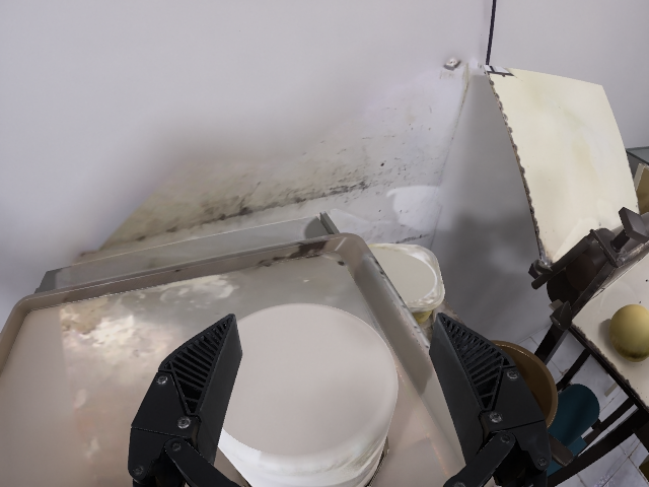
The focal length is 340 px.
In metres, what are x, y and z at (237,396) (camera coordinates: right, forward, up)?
(-0.058, 0.202, -0.101)

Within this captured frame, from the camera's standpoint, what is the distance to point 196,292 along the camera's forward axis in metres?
0.495

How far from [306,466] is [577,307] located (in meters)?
0.574

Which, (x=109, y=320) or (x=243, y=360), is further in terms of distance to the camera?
(x=109, y=320)

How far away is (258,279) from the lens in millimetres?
518

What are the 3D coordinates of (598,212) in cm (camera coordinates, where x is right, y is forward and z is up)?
(71.3, 66.8, 8.0)

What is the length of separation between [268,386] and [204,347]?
0.289 feet

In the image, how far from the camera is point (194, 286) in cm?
50.7

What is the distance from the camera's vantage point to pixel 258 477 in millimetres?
183

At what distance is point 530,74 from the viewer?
64.8 cm

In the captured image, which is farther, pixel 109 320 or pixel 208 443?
pixel 109 320

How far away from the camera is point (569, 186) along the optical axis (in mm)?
641

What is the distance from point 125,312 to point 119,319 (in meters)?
0.015

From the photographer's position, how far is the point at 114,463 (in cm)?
26.3

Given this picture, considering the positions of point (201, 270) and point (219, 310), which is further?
point (201, 270)

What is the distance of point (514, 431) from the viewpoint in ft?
0.293

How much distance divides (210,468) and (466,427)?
94mm
